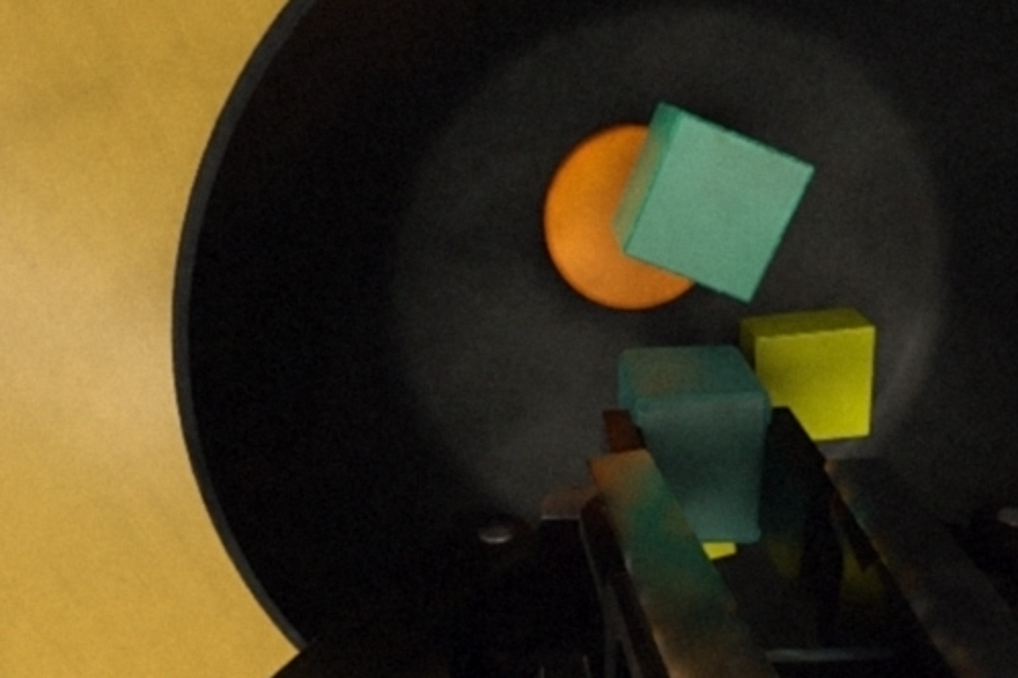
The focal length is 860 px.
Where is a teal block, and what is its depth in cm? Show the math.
Location: (675, 211)
Edges: (679, 275), (737, 133)
Size in pixels = sqrt((737 - 679)**2 + (275 - 133)**2) = 153 px
Real size ~ 2.6 cm
Depth = focal length * real size / size in pixels = 860 * 2.6 / 153 = 14.6 cm
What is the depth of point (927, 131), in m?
0.178
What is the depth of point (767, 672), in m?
0.081
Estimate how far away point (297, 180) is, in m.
0.151
